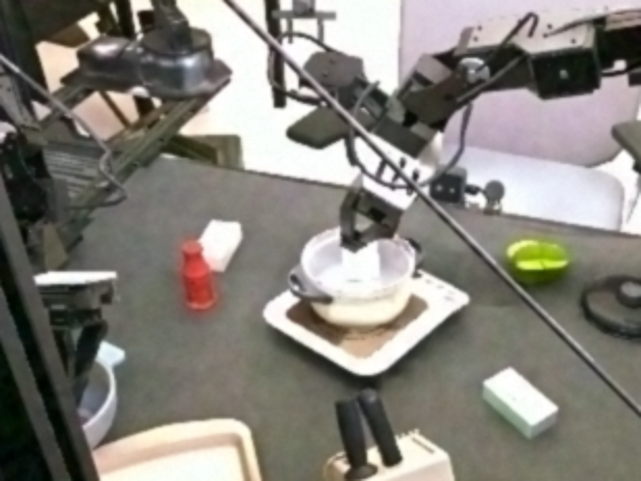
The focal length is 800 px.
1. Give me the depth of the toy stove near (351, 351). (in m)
0.793
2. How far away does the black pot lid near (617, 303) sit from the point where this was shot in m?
0.859
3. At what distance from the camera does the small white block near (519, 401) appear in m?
0.744
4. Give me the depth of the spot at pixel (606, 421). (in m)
0.740
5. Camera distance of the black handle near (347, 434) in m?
0.548
